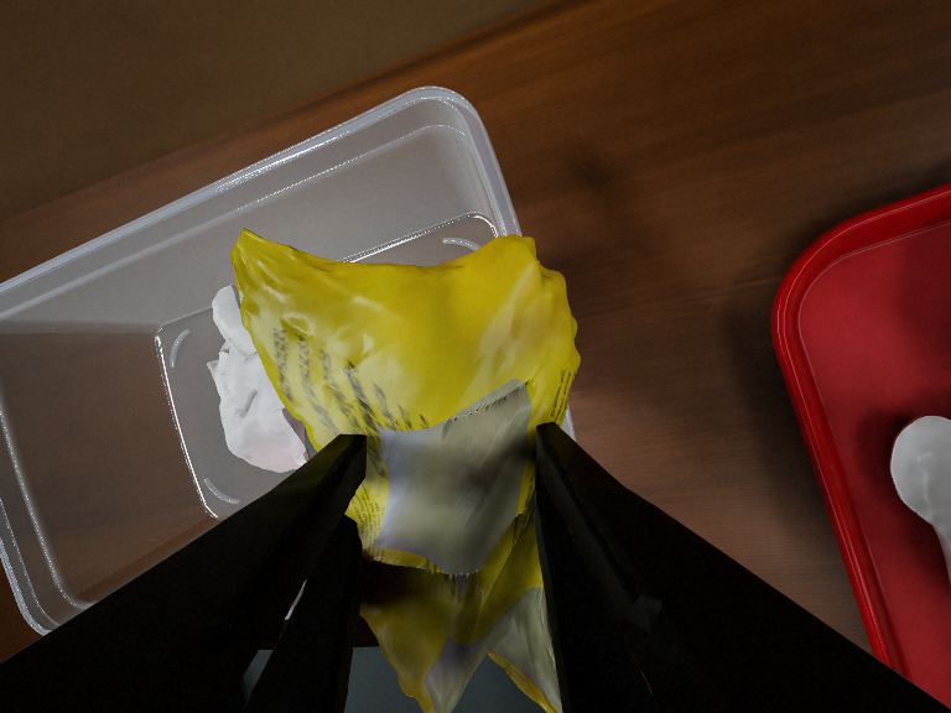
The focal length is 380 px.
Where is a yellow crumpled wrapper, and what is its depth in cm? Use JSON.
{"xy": [498, 345], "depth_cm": 8.1}
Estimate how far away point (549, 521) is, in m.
0.082
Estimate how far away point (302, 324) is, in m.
0.083
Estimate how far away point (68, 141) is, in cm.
24.5
